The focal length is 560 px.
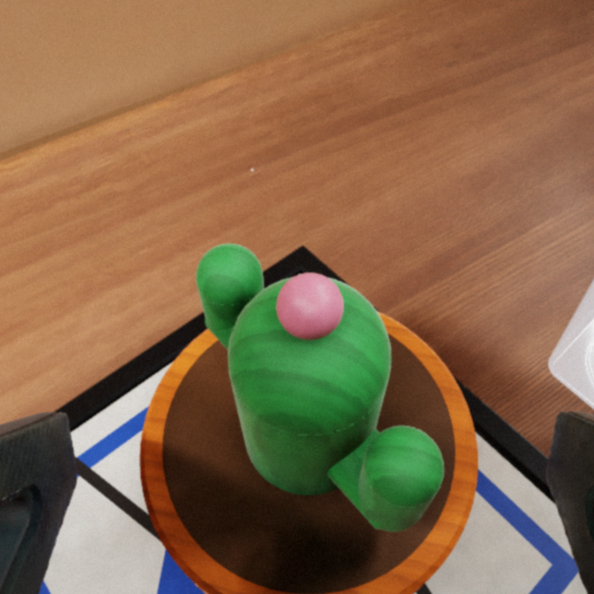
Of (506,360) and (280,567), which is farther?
(506,360)

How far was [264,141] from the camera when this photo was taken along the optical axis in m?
0.366

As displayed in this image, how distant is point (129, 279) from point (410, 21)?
0.316 meters

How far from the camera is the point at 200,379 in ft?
0.339

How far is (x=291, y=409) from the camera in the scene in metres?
0.067

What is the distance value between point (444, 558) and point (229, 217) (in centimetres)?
26.3

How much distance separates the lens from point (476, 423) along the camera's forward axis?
0.516ft

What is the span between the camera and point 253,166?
0.352 meters

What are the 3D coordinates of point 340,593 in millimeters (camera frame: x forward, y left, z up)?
(83, -6, -43)

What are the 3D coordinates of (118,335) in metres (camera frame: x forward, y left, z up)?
(0.281, 0.089, -0.019)

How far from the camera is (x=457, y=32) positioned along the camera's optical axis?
439mm

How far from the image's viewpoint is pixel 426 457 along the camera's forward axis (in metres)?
0.068

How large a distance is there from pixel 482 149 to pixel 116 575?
0.319 meters

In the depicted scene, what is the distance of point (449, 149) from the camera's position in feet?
1.178

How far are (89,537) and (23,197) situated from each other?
25.7cm

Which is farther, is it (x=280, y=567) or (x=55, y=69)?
(x=55, y=69)

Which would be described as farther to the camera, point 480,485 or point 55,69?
point 55,69
